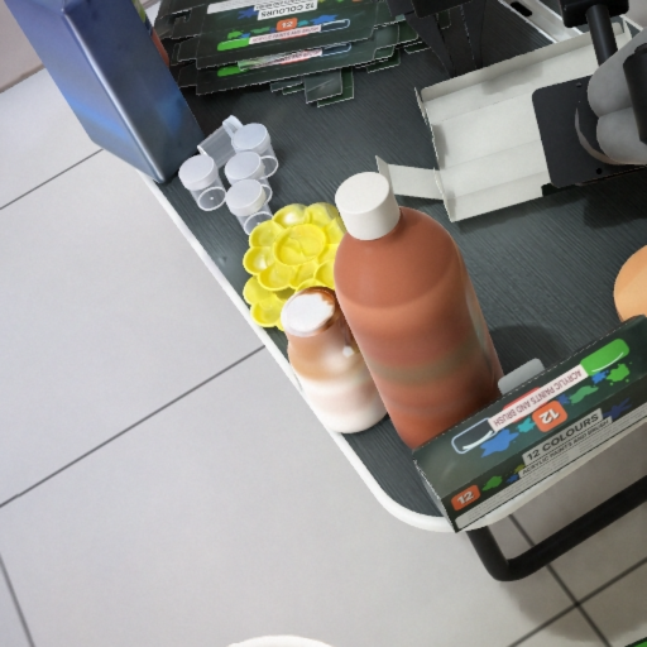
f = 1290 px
Prompt: The large reddish-brown paint bottle at x=420, y=346 is it farther from camera than the flattened printed box at x=217, y=75? Reply YES or NO.
Response: NO.

Prompt: The surface at x=287, y=605 is it farther from camera than the dark green printed box at x=554, y=430? Reply YES or NO.
Response: YES.

Prompt: The surface at x=62, y=535 is it farther from camera than the surface at x=576, y=533? Reply YES or NO.
Response: YES.

